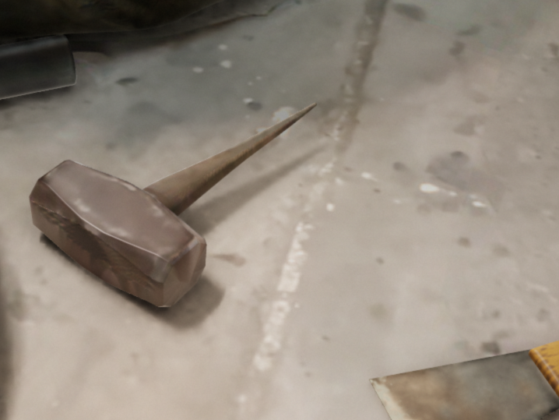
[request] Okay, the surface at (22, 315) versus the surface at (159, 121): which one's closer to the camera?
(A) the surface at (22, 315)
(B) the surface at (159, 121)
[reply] A
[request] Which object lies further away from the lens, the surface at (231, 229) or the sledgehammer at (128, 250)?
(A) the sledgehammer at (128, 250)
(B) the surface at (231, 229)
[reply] B
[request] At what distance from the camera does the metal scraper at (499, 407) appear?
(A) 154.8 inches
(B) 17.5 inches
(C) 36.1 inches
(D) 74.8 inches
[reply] B
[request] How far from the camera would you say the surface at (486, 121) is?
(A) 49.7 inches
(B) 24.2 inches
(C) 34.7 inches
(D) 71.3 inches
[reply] B
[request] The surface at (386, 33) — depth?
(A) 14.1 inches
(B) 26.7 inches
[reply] B
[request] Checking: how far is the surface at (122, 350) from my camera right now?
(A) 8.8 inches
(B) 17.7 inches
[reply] B
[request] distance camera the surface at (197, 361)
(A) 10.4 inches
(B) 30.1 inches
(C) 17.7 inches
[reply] C
